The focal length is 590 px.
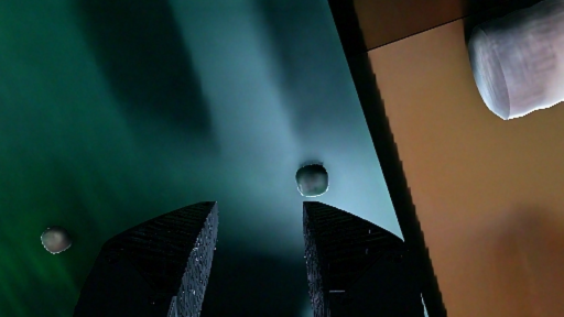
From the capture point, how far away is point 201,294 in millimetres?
185

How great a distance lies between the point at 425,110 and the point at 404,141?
26 millimetres

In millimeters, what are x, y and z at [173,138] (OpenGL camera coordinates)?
(-45, 8, -245)

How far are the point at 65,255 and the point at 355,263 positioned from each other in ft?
0.514

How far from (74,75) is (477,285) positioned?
35.0 cm

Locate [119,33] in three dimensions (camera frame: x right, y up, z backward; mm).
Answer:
(-63, 49, -228)

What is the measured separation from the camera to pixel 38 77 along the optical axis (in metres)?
0.235

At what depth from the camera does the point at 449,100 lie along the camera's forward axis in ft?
1.313

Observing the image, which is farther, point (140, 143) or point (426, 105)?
point (426, 105)

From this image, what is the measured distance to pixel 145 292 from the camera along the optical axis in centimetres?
15.0

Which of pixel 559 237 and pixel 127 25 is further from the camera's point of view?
pixel 559 237

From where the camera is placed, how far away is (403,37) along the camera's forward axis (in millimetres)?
386

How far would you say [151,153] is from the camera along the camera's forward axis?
0.812 feet

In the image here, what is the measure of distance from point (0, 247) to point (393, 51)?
25.9cm

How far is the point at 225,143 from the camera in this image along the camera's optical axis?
0.246 metres

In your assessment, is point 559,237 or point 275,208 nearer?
point 275,208

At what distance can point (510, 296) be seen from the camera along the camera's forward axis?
462 millimetres
